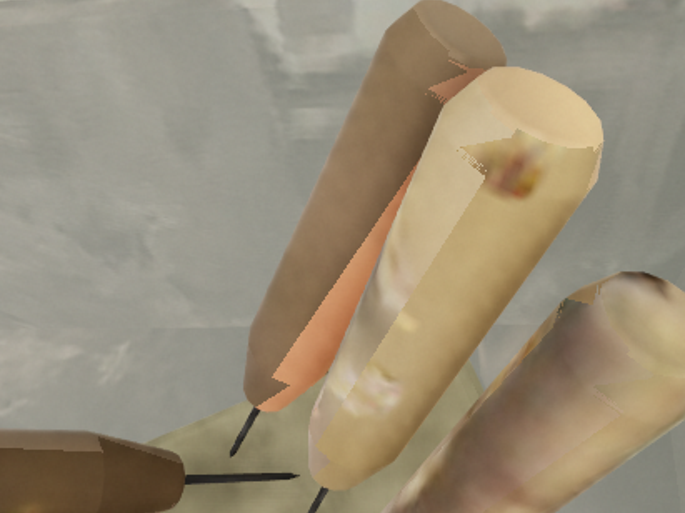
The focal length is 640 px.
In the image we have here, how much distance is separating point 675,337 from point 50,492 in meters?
0.12

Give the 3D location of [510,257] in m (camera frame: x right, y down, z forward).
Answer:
(0.022, 0.000, 0.081)

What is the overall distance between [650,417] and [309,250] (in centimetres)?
7.5

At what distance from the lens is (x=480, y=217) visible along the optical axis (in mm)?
77

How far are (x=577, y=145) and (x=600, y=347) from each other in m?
0.02

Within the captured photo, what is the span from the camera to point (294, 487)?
18.5 centimetres

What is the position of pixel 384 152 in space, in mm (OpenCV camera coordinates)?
(7, -16, 104)

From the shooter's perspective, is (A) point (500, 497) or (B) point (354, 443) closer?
(A) point (500, 497)

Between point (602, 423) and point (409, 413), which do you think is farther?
point (409, 413)

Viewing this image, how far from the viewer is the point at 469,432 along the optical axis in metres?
0.08

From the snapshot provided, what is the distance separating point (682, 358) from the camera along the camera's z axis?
2.35 inches

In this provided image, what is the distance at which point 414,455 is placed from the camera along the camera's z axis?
0.591ft

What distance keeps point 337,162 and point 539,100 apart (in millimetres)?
45

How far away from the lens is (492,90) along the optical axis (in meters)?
0.07

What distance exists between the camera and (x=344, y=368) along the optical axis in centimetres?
11.1

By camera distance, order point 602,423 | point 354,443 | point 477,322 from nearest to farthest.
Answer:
point 602,423 < point 477,322 < point 354,443

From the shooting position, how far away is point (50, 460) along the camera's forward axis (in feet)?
0.44
